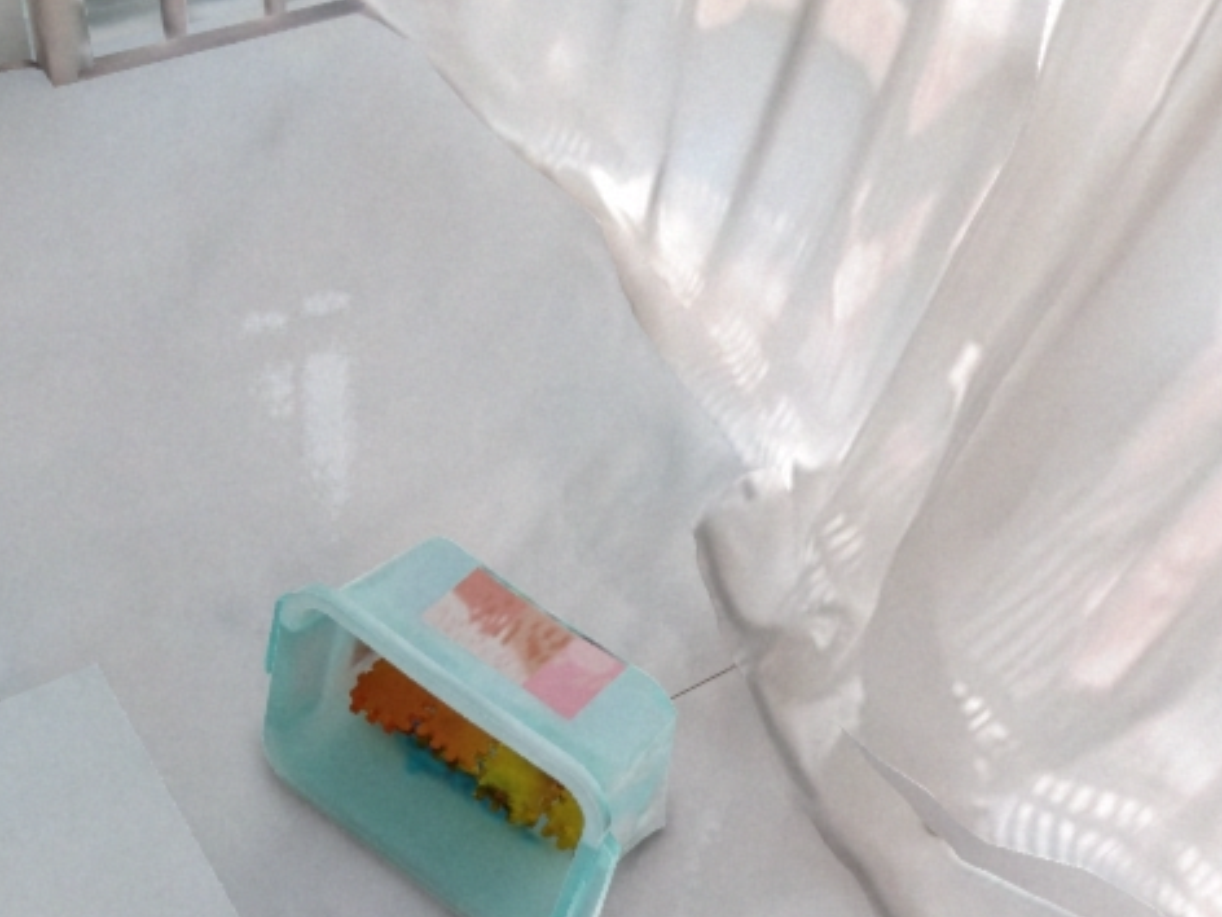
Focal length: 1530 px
How far is the clear aqua plastic box @ (557, 700) from me, looking through this camera?
1: 165.2 cm
2: 90.5 cm

2

Is the clear aqua plastic box @ (557, 700) small enough across to fit a 10 cm opening?
1: No
2: Yes

1

